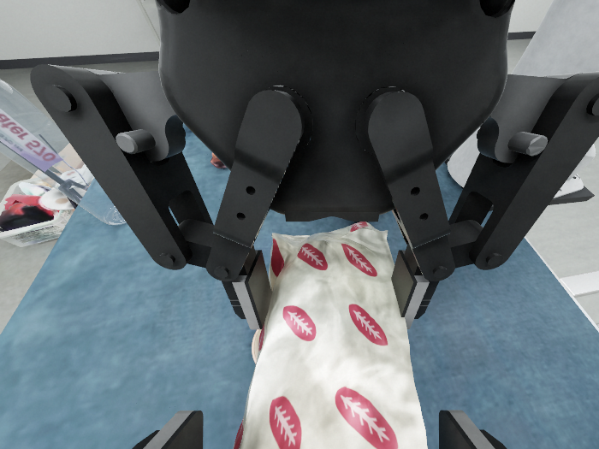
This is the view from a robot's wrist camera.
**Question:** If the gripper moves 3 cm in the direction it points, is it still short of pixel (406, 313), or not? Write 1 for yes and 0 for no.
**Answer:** 0

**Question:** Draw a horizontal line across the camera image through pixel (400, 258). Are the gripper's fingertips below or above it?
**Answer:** Below.

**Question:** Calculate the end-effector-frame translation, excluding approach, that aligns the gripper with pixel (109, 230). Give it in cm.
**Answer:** Left: 33.5 cm, then up: 9.6 cm.

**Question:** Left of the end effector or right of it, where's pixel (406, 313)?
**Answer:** Right.

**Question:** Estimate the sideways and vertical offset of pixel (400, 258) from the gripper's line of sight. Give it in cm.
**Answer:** Right: 3.8 cm, then up: 6.2 cm.

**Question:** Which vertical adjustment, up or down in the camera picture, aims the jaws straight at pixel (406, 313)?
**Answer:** Up.

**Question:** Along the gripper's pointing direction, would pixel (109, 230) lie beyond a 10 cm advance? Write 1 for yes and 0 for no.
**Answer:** 1

